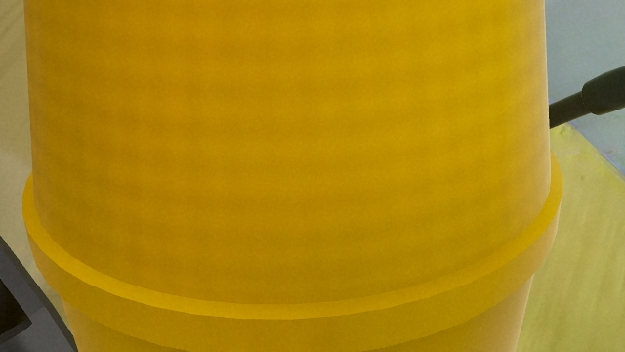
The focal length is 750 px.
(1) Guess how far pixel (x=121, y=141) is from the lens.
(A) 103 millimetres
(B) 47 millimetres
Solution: (B)
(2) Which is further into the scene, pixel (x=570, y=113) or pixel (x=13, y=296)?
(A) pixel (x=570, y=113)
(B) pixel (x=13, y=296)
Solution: (A)
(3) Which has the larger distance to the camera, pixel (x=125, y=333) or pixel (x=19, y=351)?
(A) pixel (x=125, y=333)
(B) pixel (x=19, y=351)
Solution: (B)
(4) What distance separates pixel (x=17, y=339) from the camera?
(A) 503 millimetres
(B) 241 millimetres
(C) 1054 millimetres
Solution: (B)
